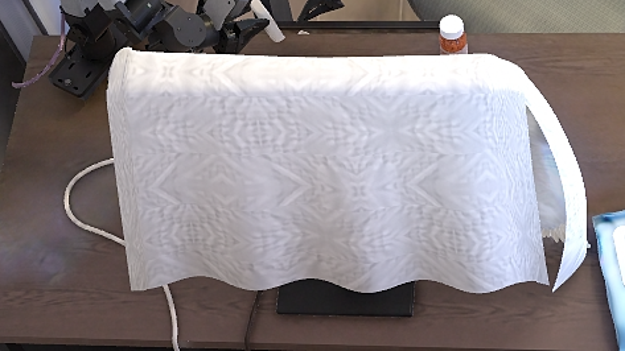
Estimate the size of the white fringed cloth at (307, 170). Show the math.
Actual size ≈ 68.6 cm
Edges: (115, 168), (581, 174)
Size in the image = √((581 − 115)² + (174 − 168)²) = 466 px
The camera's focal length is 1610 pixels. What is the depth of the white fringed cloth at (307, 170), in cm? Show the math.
Depth = focal length × actual size ÷ size in the image = 1610 × 68.6 ÷ 466 = 237.0 cm
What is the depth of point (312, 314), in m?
2.57
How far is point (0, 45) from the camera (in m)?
3.45
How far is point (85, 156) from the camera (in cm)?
281.4
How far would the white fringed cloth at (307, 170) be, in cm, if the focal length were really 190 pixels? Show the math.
Depth = focal length × actual size ÷ size in the image = 190 × 68.6 ÷ 466 = 28.0 cm
